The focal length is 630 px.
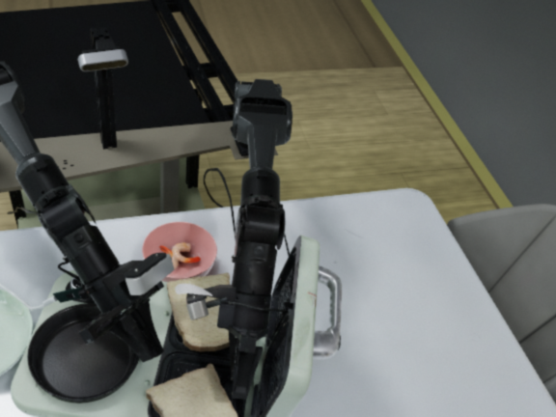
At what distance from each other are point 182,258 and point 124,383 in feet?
0.93

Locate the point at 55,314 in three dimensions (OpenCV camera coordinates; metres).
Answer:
(-0.342, 0.163, 0.960)

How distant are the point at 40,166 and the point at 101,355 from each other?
0.30 metres

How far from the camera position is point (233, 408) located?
89.7 centimetres

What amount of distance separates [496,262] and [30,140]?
91.0cm

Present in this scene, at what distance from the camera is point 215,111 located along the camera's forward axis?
1525 millimetres

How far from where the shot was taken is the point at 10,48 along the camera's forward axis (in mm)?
1621

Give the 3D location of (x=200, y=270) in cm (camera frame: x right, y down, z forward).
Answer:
(-14.1, 11.3, 114.0)

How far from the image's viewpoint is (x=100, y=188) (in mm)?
1857

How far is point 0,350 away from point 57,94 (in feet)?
2.42

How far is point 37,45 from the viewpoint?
1646 mm

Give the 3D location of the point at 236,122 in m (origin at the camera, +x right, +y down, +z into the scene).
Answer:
(-0.067, -0.140, 1.027)

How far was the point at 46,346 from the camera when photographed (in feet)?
3.12

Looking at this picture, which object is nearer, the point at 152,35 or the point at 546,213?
the point at 546,213

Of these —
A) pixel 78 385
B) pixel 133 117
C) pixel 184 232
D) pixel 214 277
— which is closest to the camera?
pixel 78 385

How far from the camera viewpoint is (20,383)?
0.90 meters

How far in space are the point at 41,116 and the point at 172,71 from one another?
36.3 cm

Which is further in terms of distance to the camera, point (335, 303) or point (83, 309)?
point (83, 309)

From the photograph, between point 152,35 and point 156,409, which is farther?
point 152,35

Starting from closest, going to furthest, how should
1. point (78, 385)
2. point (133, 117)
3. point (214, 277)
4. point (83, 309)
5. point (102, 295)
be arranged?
point (102, 295) → point (78, 385) → point (83, 309) → point (214, 277) → point (133, 117)

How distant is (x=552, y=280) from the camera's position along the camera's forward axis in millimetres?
1206

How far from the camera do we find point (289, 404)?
794 millimetres

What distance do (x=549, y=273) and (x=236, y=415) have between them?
67.4 cm
